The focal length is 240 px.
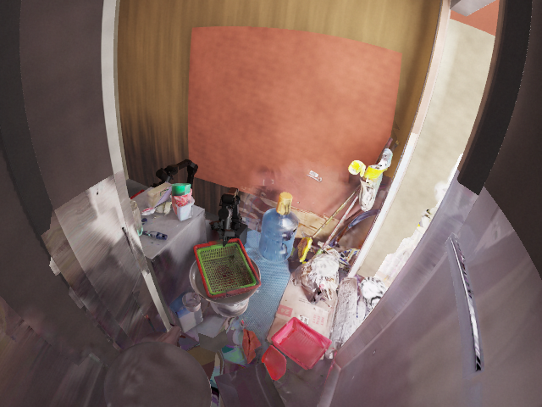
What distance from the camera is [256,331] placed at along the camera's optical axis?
1336 millimetres

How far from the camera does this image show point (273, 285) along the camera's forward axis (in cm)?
165.4

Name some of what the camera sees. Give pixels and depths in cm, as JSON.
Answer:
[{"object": "green plastic basket", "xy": [236, 258], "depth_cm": 131.9}, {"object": "red plastic basket", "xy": [307, 338], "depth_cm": 132.4}, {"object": "plastic container", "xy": [186, 214], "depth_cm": 114.8}, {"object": "big blue water jug", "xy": [272, 233], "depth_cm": 165.9}]

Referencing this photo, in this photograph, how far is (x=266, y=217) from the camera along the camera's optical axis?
1696 mm

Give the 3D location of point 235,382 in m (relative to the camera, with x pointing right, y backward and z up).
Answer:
(-0.158, -0.876, -0.806)

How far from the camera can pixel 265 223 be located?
1.68 meters

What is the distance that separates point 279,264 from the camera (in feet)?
5.97

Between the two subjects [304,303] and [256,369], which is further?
[304,303]

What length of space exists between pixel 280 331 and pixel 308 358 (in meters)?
0.24

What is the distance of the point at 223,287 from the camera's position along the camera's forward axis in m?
1.17

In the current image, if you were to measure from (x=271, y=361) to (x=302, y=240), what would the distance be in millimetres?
946

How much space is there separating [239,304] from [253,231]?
2.839 feet

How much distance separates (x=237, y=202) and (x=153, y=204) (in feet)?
1.76

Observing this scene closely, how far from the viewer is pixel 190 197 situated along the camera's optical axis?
113.1cm

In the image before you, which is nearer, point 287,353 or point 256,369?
point 256,369

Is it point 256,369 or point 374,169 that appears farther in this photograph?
point 374,169

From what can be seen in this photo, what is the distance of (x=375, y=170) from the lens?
48.12 inches

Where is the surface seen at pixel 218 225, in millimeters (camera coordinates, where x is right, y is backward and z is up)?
(-277, -1247, -118)
